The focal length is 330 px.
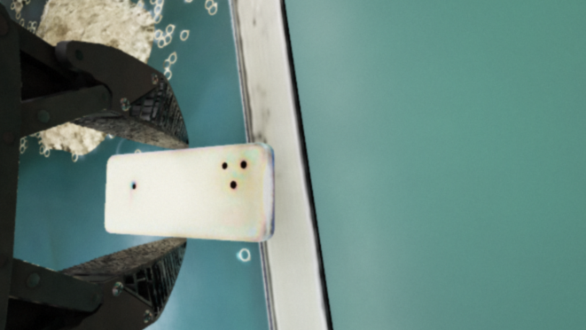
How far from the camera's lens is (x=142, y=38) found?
28.5cm

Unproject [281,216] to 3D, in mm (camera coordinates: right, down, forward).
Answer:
(-8, 33, 219)

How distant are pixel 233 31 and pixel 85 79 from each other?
0.15m

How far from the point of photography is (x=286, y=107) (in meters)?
0.22

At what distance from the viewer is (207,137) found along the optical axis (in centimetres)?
25.1

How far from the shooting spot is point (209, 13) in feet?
0.85

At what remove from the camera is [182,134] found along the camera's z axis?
179mm

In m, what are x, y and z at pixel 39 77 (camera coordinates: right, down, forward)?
(-0.075, -0.026, 0.102)

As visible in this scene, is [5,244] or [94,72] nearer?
[5,244]

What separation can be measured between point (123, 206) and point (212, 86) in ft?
0.34

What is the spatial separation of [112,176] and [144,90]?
104mm

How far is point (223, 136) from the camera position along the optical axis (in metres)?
0.24

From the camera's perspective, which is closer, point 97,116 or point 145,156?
point 97,116

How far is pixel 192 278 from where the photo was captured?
0.811 feet

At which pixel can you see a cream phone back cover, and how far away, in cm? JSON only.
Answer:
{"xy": [206, 200], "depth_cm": 18.1}

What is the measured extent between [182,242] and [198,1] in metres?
0.19

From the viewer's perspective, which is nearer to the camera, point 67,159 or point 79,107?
point 79,107

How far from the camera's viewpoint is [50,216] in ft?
1.07
